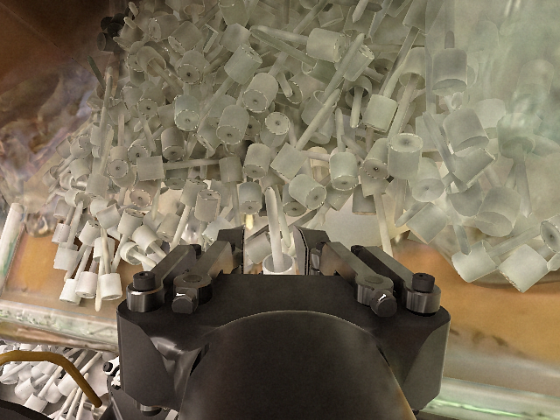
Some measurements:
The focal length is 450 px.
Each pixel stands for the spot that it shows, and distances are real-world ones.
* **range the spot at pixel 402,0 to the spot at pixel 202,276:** 294 mm
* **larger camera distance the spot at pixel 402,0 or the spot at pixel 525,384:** the spot at pixel 402,0
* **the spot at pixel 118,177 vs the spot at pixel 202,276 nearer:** the spot at pixel 202,276
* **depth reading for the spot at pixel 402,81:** 312 mm
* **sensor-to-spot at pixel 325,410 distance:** 66 mm
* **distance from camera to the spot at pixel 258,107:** 310 mm
